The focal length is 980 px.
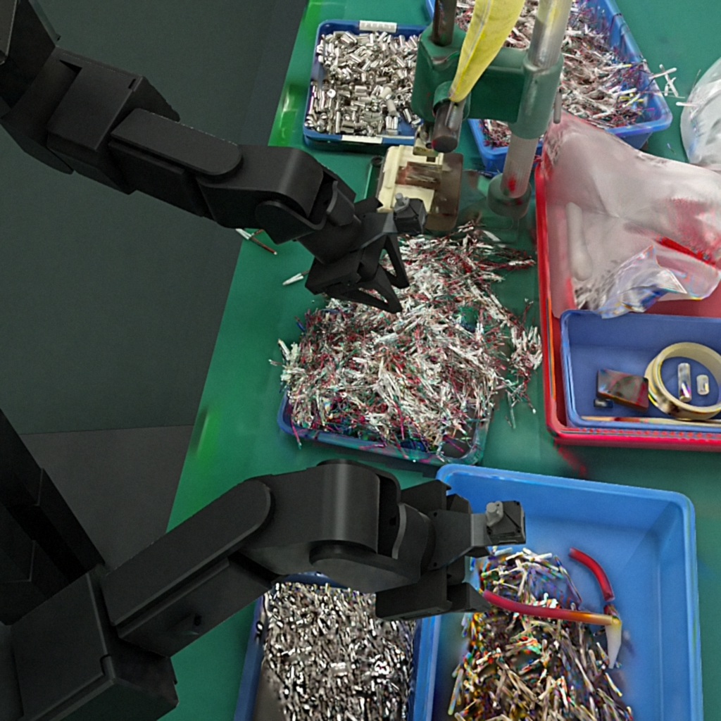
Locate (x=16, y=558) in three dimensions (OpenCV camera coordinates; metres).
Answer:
(-0.385, 0.221, 1.092)

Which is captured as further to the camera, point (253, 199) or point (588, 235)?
point (588, 235)

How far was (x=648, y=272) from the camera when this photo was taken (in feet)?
3.284

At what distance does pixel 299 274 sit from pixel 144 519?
0.590 m

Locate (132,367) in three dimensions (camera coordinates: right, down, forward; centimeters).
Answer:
(-45.9, 1.5, 196.0)

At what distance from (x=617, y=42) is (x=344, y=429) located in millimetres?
667

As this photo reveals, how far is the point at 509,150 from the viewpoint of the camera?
110.4cm

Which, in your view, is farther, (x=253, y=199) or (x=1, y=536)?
(x=1, y=536)

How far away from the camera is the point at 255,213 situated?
91.0 centimetres

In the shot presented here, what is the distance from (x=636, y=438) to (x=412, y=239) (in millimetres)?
367

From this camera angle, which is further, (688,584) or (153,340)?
(153,340)

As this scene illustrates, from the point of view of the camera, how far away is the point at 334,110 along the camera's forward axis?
4.145 ft

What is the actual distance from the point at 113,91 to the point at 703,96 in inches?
29.43

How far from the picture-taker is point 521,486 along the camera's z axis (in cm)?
96.2

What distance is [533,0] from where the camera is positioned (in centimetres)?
133.0

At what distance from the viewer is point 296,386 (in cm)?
104.7

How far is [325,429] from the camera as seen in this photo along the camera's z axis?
1.036 meters
